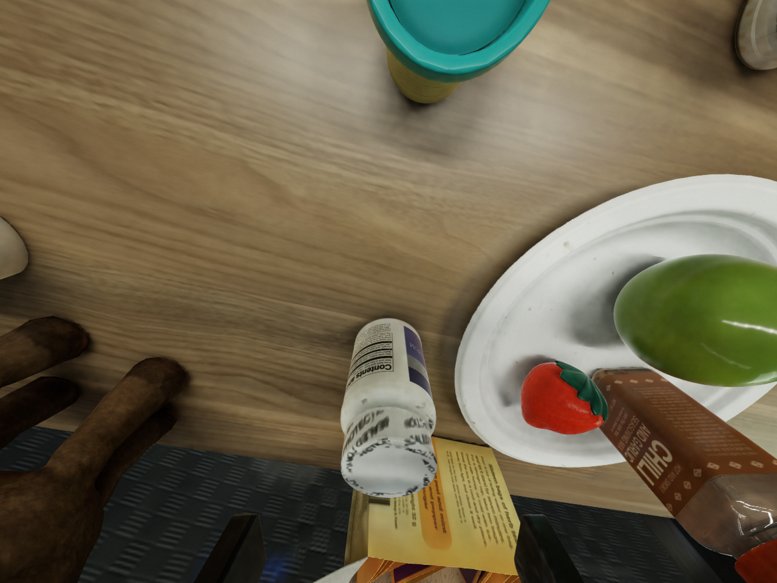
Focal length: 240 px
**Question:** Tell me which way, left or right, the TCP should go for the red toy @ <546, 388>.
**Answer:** right

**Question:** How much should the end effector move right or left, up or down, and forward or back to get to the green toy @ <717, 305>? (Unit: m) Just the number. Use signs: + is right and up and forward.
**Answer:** (+0.135, +0.061, +0.030)

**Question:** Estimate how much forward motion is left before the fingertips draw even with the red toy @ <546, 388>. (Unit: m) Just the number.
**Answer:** 0.066

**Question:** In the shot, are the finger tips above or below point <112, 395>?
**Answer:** below

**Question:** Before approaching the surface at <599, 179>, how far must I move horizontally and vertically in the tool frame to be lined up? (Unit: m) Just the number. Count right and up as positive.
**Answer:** (+0.112, +0.117)

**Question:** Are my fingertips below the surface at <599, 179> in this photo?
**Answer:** yes

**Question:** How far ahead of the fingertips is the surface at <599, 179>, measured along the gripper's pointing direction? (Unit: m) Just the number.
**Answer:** 0.075

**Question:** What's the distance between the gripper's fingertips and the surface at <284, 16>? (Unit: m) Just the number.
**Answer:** 0.194

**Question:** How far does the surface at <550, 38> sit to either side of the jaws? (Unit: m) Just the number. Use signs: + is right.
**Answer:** +0.070

